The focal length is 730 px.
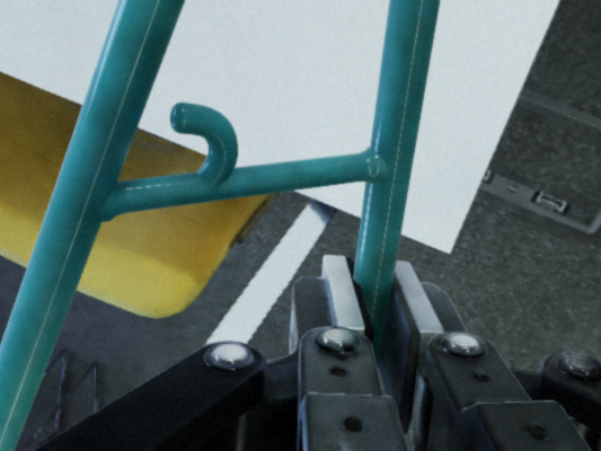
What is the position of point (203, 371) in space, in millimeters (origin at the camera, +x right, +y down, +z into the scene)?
(-15, 22, 111)

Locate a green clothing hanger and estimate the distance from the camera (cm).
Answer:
(65,220), 11.3 cm

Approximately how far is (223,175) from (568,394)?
0.215 ft

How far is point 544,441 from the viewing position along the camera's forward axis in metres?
0.09

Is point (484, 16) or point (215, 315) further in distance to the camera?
point (215, 315)

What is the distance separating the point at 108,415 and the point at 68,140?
0.89 m

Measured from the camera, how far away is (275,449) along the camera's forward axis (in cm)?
11.6

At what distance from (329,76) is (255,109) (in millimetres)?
76

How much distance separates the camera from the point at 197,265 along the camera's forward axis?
2.609ft

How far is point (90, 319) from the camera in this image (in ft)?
6.70

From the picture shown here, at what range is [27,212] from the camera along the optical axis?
854 millimetres

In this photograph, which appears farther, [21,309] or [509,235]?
[509,235]

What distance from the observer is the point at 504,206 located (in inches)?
54.78

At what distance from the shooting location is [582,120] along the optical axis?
125.2 cm

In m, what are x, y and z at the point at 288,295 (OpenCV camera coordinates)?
(-0.029, 0.166, 1.719)

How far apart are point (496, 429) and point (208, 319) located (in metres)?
1.80

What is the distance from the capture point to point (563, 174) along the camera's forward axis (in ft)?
4.31

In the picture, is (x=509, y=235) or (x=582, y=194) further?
(x=509, y=235)
